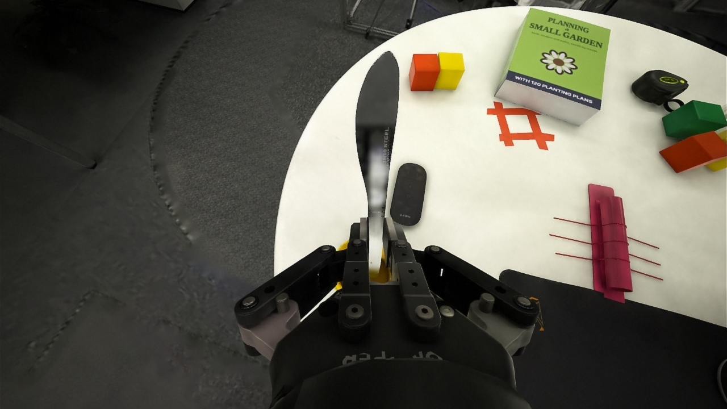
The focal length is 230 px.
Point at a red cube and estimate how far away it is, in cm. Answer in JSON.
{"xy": [427, 67], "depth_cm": 45.5}
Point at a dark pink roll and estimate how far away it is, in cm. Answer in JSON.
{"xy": [605, 207], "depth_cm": 38.7}
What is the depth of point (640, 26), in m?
0.591
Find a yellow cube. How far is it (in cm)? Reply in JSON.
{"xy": [446, 62], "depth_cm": 46.2}
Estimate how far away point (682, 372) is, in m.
0.318
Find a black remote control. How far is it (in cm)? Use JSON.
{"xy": [405, 200], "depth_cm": 39.6}
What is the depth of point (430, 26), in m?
0.577
